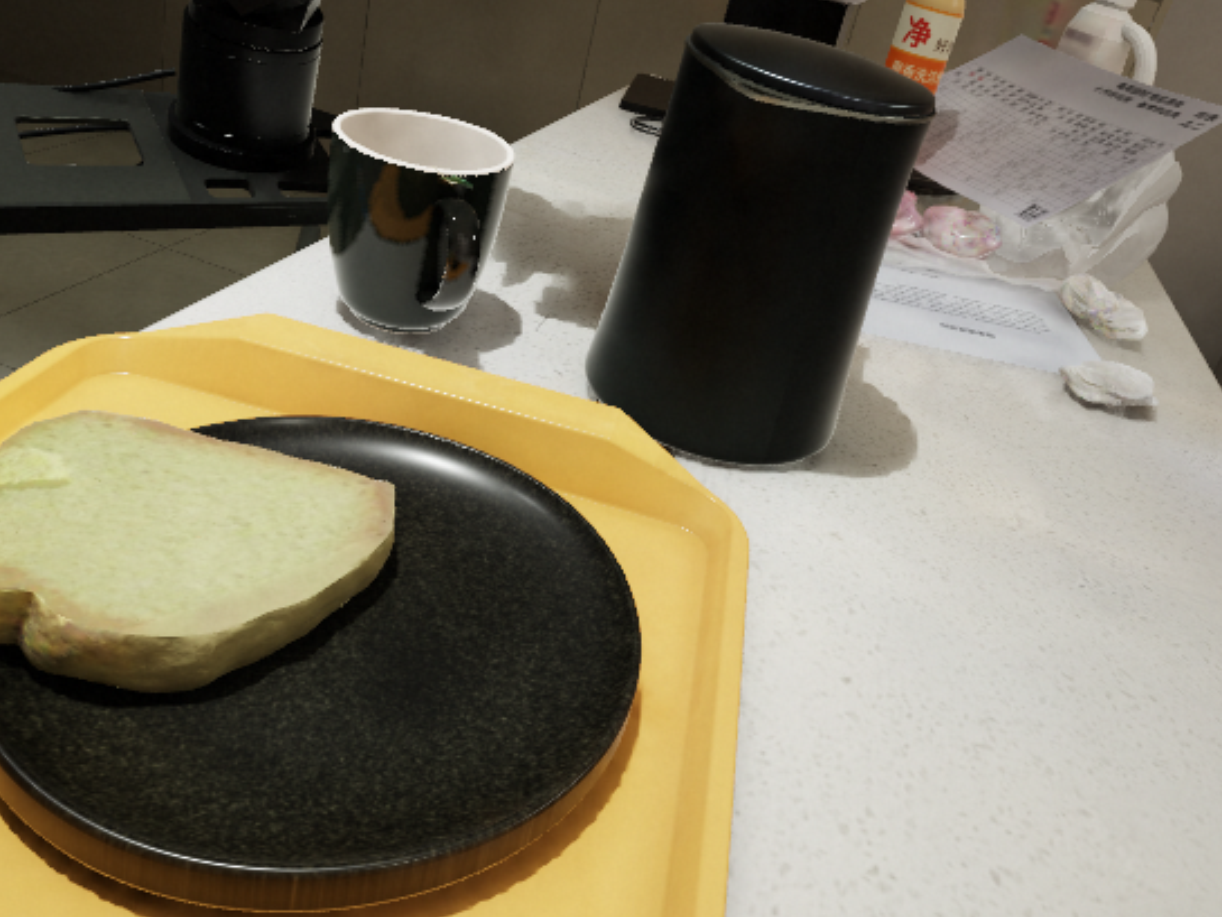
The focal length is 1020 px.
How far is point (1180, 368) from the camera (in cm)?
77.4
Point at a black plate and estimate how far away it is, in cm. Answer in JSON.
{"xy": [427, 763], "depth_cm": 29.1}
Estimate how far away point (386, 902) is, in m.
0.261
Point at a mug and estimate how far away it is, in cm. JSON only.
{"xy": [445, 173], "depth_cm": 48.1}
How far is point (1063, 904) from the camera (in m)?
0.314
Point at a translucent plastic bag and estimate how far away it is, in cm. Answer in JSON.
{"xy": [1108, 232], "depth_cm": 80.9}
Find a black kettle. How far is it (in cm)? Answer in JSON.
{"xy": [839, 142], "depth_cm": 42.9}
